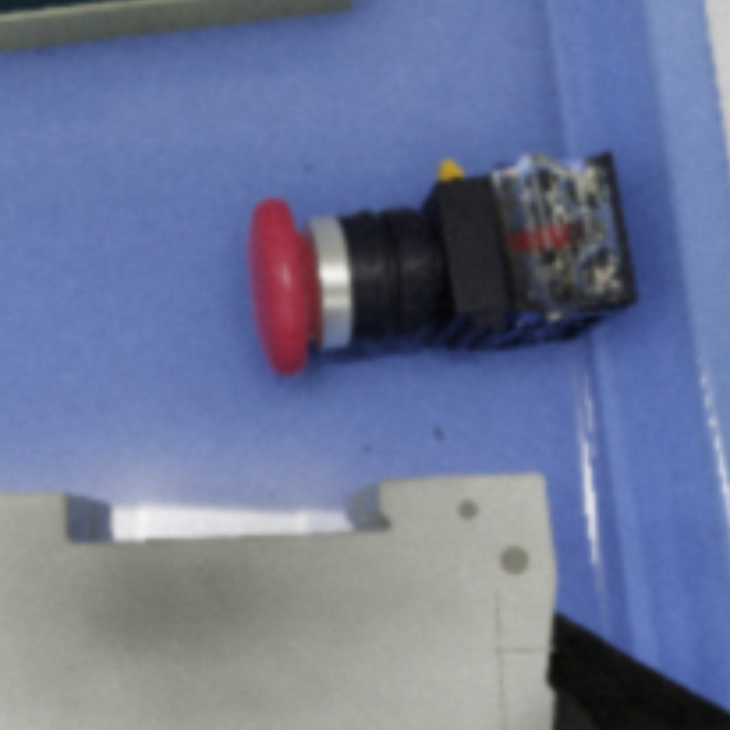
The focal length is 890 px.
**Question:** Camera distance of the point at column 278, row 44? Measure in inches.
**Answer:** About 9 inches

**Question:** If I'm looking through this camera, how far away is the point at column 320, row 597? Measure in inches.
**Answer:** About 4 inches

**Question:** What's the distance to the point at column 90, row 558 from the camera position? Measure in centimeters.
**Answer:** About 10 centimeters

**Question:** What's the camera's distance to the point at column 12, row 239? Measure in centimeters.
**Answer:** About 22 centimeters

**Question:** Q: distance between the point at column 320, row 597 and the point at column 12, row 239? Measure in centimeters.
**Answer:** About 16 centimeters

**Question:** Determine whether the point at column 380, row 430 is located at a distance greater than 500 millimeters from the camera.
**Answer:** No

